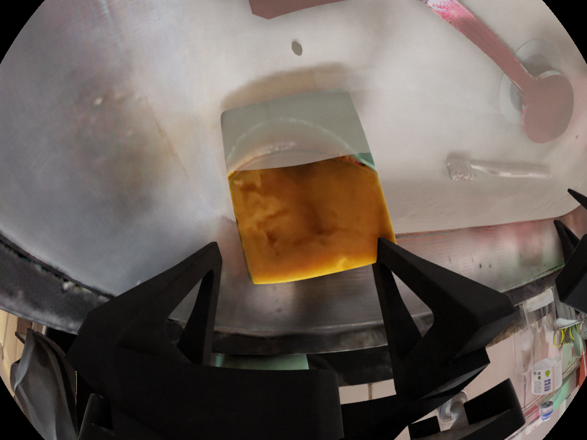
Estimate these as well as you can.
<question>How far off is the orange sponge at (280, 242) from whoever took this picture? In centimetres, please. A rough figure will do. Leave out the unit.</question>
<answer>11</answer>
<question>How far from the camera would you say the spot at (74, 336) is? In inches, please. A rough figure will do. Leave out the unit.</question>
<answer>4</answer>
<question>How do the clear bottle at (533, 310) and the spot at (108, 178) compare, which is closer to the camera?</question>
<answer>spot at (108, 178)</answer>
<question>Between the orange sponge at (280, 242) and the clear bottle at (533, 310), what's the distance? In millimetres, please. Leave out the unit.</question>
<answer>403</answer>
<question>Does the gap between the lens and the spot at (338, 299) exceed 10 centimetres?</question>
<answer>yes</answer>
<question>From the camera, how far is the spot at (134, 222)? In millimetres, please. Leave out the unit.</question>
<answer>85</answer>
